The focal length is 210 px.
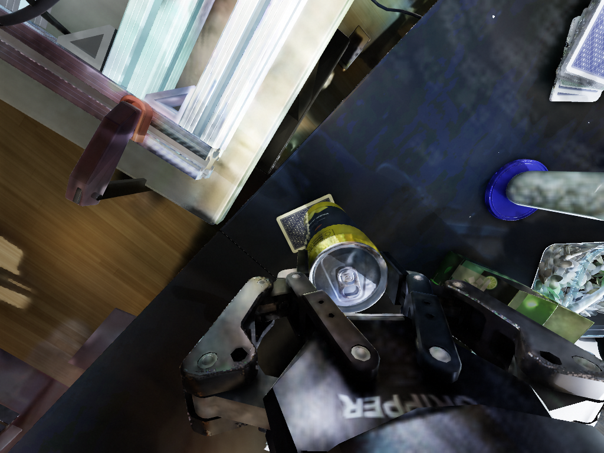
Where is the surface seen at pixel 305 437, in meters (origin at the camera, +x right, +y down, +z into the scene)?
(0.001, 0.051, 0.052)

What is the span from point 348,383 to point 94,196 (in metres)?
0.24

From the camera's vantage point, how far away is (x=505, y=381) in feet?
0.22

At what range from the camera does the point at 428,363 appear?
0.216 feet

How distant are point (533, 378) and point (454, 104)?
32.2 cm

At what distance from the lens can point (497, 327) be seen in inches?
3.66

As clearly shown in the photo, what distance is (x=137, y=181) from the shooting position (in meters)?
0.24

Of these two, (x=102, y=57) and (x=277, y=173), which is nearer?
(x=102, y=57)

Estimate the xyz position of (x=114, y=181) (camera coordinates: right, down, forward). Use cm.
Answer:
(-18.5, -4.5, 21.1)

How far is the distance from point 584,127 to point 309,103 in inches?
28.91

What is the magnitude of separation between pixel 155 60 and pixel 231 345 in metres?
0.24

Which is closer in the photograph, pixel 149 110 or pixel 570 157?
pixel 149 110

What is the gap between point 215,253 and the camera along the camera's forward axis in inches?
13.08

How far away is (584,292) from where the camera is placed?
1.075 ft

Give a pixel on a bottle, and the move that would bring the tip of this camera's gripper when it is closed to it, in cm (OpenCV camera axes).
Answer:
(548, 191), offset (26.0, -6.8, 8.2)

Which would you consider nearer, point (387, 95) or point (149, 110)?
point (149, 110)

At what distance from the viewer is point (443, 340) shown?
0.07 m

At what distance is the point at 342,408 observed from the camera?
0.190ft
